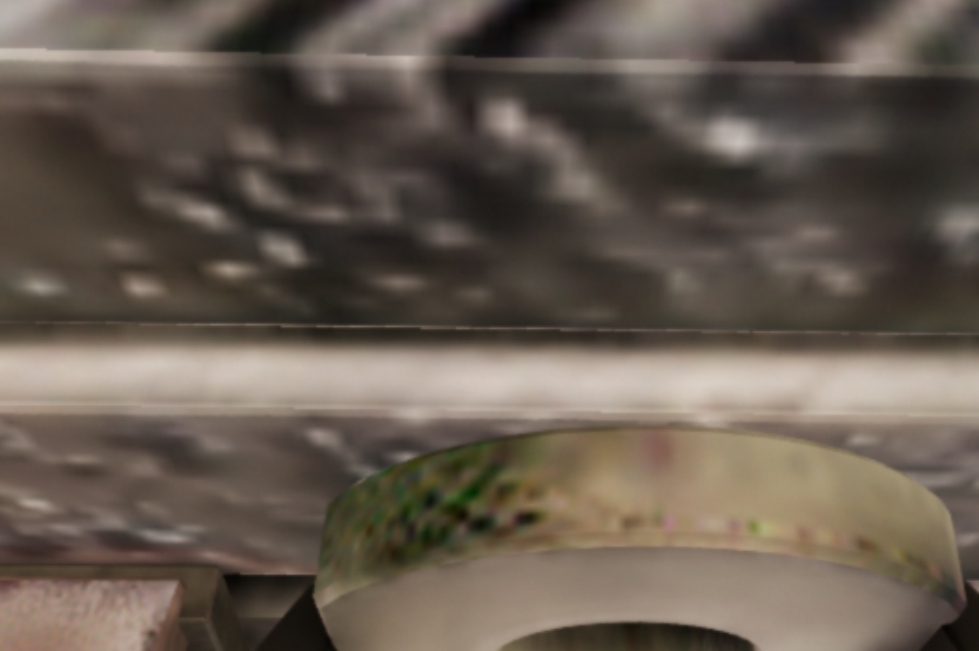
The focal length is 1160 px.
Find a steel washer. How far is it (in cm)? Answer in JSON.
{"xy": [747, 562], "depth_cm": 6.3}
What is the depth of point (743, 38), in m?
0.09
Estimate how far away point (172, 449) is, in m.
0.13
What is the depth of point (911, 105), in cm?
8.9
